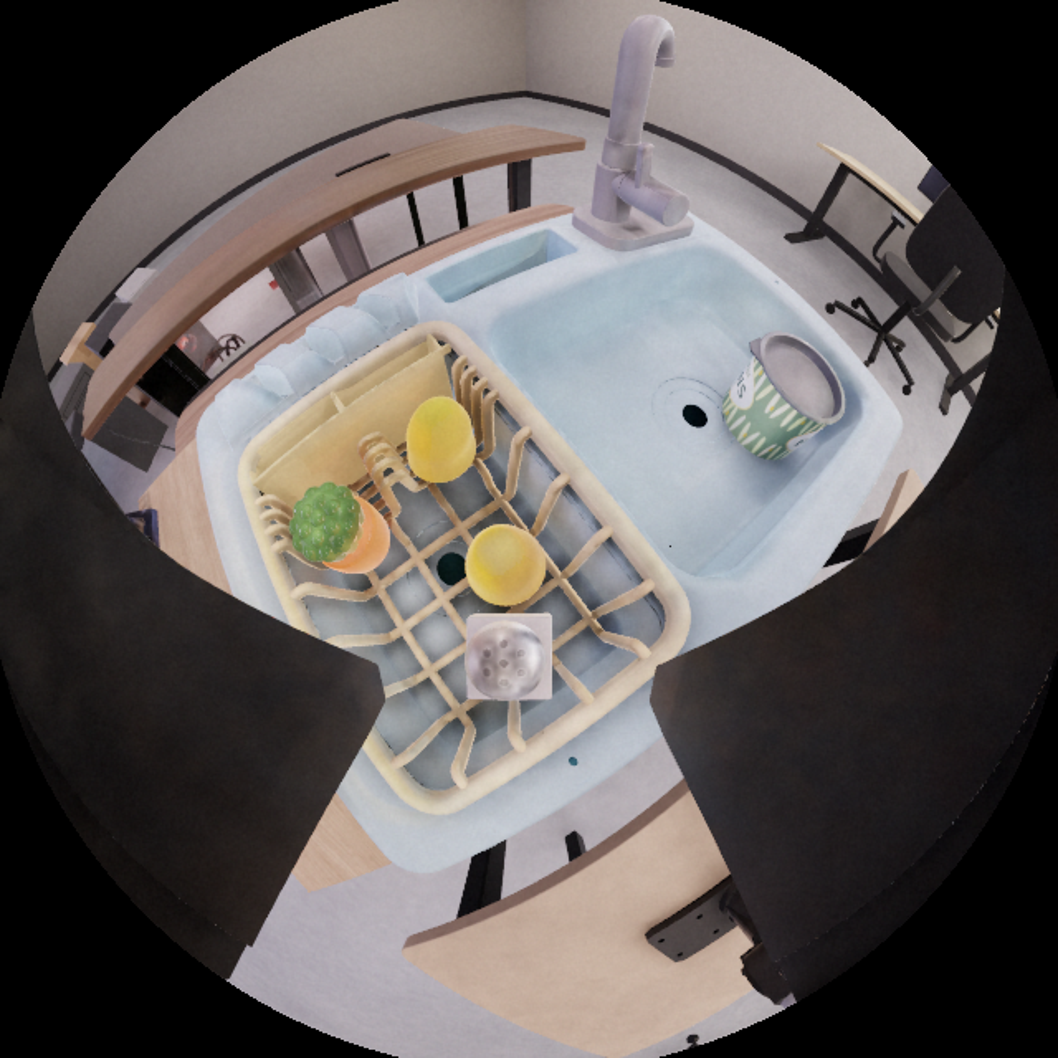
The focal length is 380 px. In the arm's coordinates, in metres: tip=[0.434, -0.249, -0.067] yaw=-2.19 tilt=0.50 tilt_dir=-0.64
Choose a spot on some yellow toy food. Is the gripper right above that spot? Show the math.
Yellow toy food: at (521, 561)
Going straight down, the gripper lands at: (517, 679)
Error right in the image ~ 0.001 m
Error up in the image ~ 0.041 m
Image right, in the arm's axes = (cos(yaw), sin(yaw)) = (cos(-2.19), sin(-2.19)) = (-0.580, -0.814)
Image up, in the arm's axes = (-sin(yaw), cos(yaw)) = (0.814, -0.580)
Move = error right * image right + error up * image up = 0.001 * (-0.580, -0.814) + 0.041 * (0.814, -0.580) = (0.033, -0.025) m
Target = tip + move = (0.434, -0.249) + (0.033, -0.025) = (0.467, -0.274) m
Length of the move = sqrt(0.033**2 + (-0.025)**2) = 0.041 m
Lined up (within 0.02 m)? 0.041 >= 0.02, so no
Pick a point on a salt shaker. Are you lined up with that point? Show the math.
Salt shaker: at (509, 652)
Going straight down, the gripper lands at: (517, 679)
Error right in the image ~ -0.002 m
Error up in the image ~ 0.007 m
Image right, in the arm's axes = (cos(yaw), sin(yaw)) = (cos(-2.19), sin(-2.19)) = (-0.580, -0.814)
Image up, in the arm's axes = (-sin(yaw), cos(yaw)) = (0.814, -0.580)
Move = error right * image right + error up * image up = -0.002 * (-0.580, -0.814) + 0.007 * (0.814, -0.580) = (0.007, -0.002) m
Target = tip + move = (0.434, -0.249) + (0.007, -0.002) = (0.441, -0.251) m
Length of the move = sqrt(0.007**2 + (-0.002)**2) = 0.007 m
Lined up (within 0.02 m)? 0.007 < 0.02, so yes
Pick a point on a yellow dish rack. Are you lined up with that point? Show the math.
Yellow dish rack: at (338, 417)
Going straight down, the gripper lands at: (517, 679)
Error right in the image ~ -0.081 m
Error up in the image ~ 0.101 m
Image right, in the arm's axes = (cos(yaw), sin(yaw)) = (cos(-2.19), sin(-2.19)) = (-0.580, -0.814)
Image up, in the arm's axes = (-sin(yaw), cos(yaw)) = (0.814, -0.580)
Move = error right * image right + error up * image up = -0.081 * (-0.580, -0.814) + 0.101 * (0.814, -0.580) = (0.129, 0.007) m
Target = tip + move = (0.434, -0.249) + (0.129, 0.007) = (0.563, -0.242) m
Length of the move = sqrt(0.129**2 + 0.007**2) = 0.129 m
Lined up (within 0.02 m)? 0.129 >= 0.02, so no
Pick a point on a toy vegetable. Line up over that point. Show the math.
Toy vegetable: at (334, 524)
Going straight down, the gripper lands at: (517, 679)
Error right in the image ~ -0.068 m
Error up in the image ~ 0.049 m
Image right, in the arm's axes = (cos(yaw), sin(yaw)) = (cos(-2.19), sin(-2.19)) = (-0.580, -0.814)
Image up, in the arm's axes = (-sin(yaw), cos(yaw)) = (0.814, -0.580)
Move = error right * image right + error up * image up = -0.068 * (-0.580, -0.814) + 0.049 * (0.814, -0.580) = (0.079, 0.027) m
Target = tip + move = (0.434, -0.249) + (0.079, 0.027) = (0.513, -0.222) m
Length of the move = sqrt(0.079**2 + 0.027**2) = 0.083 m
Lined up to begin with (within 0.02 m)? 0.083 >= 0.02, so no
